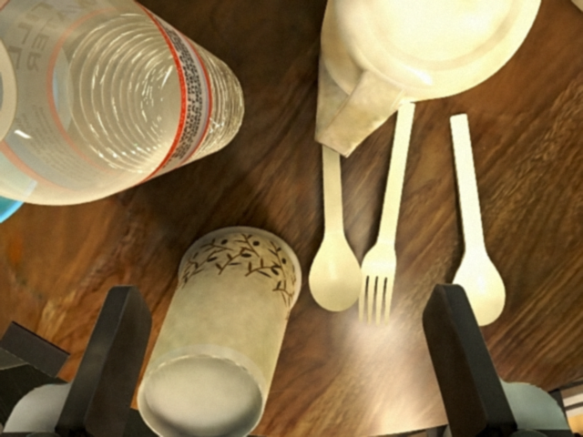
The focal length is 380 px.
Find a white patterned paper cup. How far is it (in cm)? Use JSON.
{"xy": [179, 394], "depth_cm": 17.5}
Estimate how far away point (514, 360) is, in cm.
28.9
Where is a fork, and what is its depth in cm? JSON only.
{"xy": [374, 259], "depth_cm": 26.8}
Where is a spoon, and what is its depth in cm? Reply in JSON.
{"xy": [332, 264], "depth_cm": 27.0}
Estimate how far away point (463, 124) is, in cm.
24.2
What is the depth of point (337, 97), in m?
0.232
